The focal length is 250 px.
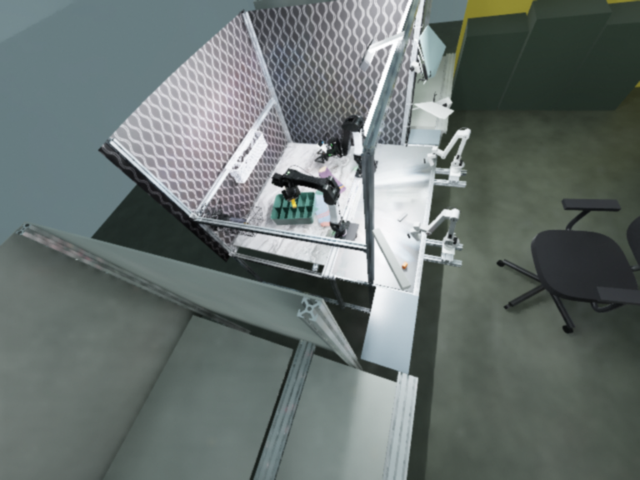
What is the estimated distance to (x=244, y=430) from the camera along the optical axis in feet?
3.881

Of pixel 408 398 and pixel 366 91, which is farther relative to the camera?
pixel 366 91

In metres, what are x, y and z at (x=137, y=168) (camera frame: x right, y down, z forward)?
(-0.813, -0.317, 1.099)

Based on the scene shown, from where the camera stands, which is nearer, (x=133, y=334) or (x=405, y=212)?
(x=133, y=334)

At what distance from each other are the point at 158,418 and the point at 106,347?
0.485 metres

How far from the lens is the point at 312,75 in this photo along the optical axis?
172.5cm

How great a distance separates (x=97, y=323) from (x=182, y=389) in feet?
1.831

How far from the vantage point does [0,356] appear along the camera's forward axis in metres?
0.821

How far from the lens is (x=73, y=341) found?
1.006 metres

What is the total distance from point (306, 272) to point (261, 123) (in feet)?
4.007

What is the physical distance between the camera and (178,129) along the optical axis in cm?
130.9

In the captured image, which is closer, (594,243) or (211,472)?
(211,472)

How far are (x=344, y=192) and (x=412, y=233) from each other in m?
0.632

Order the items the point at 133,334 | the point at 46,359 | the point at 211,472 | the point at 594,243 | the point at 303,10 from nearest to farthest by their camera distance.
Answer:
the point at 46,359
the point at 211,472
the point at 133,334
the point at 303,10
the point at 594,243

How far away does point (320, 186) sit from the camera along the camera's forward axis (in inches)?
49.62

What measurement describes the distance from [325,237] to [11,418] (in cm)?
132.2

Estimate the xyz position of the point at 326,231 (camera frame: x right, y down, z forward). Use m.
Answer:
(0.043, -0.060, 1.688)

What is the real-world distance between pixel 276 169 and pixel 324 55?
88.6cm

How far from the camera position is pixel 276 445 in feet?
3.705

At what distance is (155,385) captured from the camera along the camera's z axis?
54.09 inches

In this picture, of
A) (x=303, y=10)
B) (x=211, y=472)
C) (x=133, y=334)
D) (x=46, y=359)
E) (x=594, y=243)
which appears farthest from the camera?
(x=594, y=243)

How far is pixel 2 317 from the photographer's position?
0.811 meters

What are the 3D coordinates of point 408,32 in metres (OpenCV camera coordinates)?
(0.329, -0.770, 0.916)
